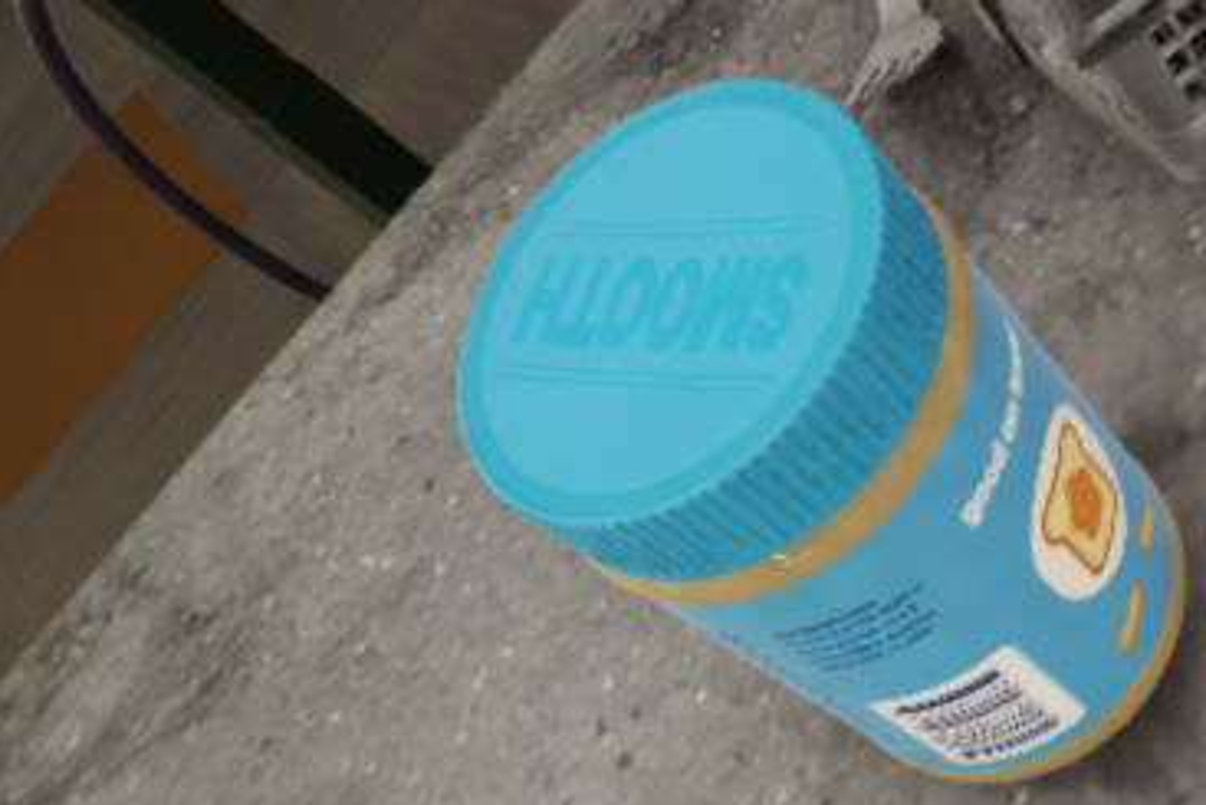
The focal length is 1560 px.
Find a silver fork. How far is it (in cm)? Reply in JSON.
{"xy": [895, 54], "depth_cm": 38.8}
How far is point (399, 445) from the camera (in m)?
0.436
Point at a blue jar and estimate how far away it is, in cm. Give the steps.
Position in the image: (1072, 593)
Edge pixels: (806, 696), (1077, 389)
Size in the image = √((1077 − 806)² + (696 − 389)²) = 409 px
Real size ≈ 6.6 cm
Depth = focal length × real size ÷ size in the image = 1560 × 6.6 ÷ 409 = 25.2 cm
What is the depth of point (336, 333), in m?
0.475
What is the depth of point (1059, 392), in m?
0.247
